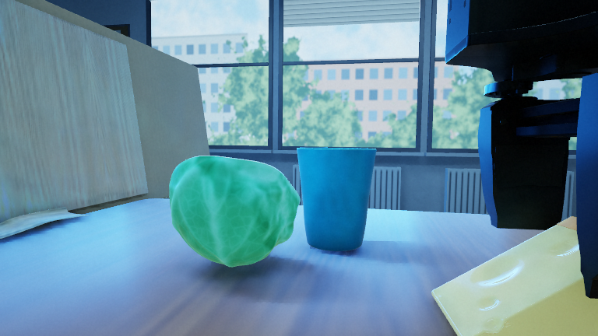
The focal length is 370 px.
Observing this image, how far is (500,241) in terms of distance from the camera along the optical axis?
0.728ft

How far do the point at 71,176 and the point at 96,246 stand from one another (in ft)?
0.369

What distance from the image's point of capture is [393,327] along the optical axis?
11.7cm

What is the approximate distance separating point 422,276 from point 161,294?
107mm

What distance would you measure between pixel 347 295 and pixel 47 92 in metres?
0.263

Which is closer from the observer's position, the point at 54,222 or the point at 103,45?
the point at 54,222

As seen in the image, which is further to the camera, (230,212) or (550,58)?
(230,212)

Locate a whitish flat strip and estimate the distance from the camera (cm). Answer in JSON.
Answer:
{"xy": [11, 229], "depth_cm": 22.0}

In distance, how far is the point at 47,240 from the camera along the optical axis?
21.2 cm

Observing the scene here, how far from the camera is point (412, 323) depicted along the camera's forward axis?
12.0 cm

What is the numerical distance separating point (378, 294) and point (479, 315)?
0.040 metres

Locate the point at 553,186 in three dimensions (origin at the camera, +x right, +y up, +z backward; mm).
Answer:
(96, -7, -142)

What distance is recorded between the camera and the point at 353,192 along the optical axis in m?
0.189

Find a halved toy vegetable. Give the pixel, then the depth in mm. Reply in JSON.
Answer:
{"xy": [247, 225], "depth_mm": 142}

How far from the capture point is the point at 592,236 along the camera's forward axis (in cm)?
8.5

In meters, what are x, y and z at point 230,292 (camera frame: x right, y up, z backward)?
(-0.026, -0.047, -0.142)

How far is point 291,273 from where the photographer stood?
0.164 meters

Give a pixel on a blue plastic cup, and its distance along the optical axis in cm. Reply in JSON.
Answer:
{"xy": [332, 195], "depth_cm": 18.9}

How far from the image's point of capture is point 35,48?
0.881ft

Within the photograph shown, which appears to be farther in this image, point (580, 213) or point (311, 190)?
point (311, 190)
